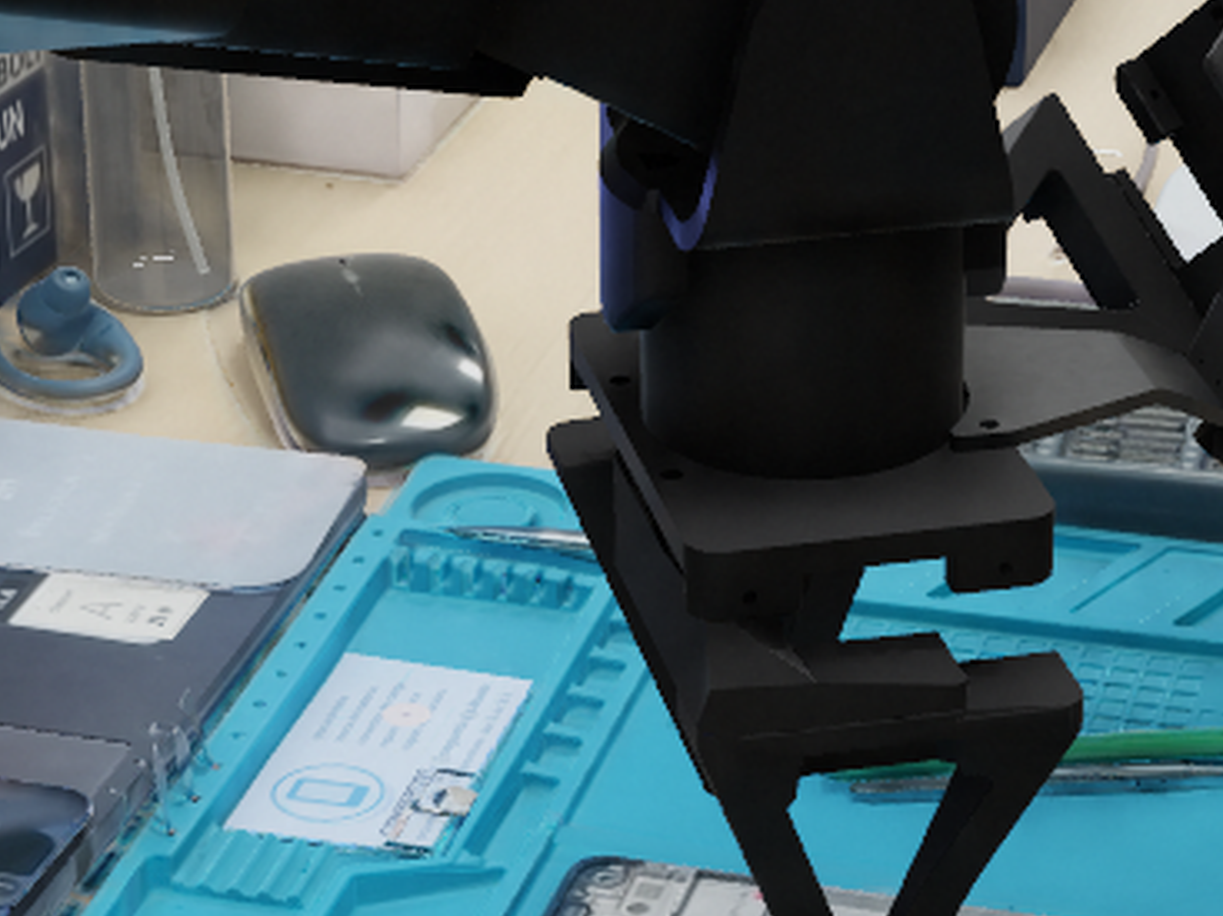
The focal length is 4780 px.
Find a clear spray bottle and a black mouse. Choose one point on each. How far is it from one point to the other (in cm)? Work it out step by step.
Clear spray bottle: pixel (134, 231), depth: about 131.5 cm
Black mouse: pixel (401, 324), depth: about 126.1 cm
Difference in the image plane: about 8.5 cm
Depth difference = 131.5 - 126.1 = 5.4 cm
Total distance = sqrt(difference in the image plane^2 + depth difference^2) = sqrt(8.5^2 + 5.4^2) = 10.1 cm
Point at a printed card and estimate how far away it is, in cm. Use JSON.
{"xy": [321, 771], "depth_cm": 109.9}
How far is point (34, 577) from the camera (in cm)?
115.7
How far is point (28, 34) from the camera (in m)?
0.639
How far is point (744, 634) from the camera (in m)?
0.803
